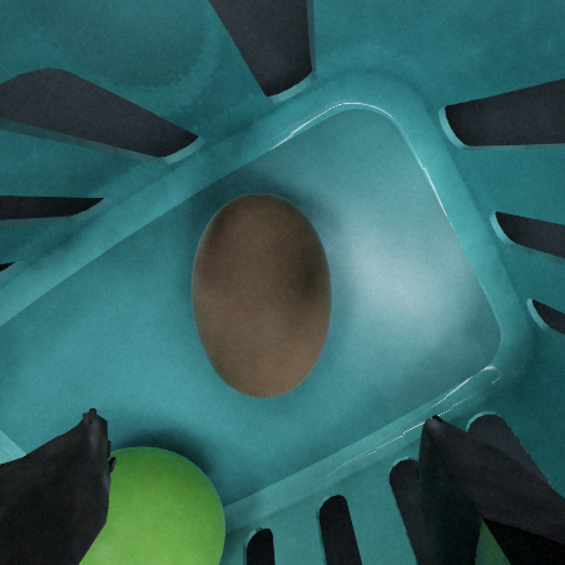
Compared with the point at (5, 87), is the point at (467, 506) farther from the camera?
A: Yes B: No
B
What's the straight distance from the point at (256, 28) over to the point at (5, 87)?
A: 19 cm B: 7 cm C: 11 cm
B
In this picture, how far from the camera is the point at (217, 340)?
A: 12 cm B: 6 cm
A
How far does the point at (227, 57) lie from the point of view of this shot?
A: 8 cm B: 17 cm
A
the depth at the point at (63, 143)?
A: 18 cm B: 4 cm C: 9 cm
C
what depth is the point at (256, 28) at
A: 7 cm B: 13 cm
B
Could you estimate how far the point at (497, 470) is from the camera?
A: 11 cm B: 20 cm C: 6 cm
C
